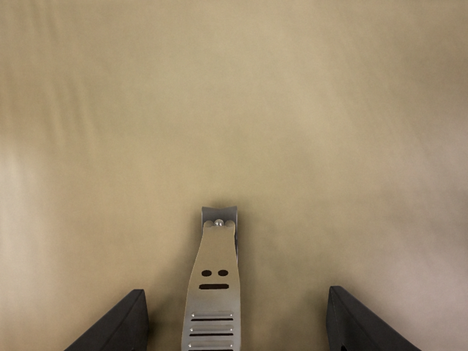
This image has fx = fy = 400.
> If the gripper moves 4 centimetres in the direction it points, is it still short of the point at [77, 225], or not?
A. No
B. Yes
A
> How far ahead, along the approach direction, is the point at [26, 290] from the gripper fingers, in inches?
0.3 inches
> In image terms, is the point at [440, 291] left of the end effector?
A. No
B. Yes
A
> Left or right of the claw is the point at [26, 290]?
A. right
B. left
B
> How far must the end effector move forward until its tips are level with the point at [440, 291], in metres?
0.005 metres
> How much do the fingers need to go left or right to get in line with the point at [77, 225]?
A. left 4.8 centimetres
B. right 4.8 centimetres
A
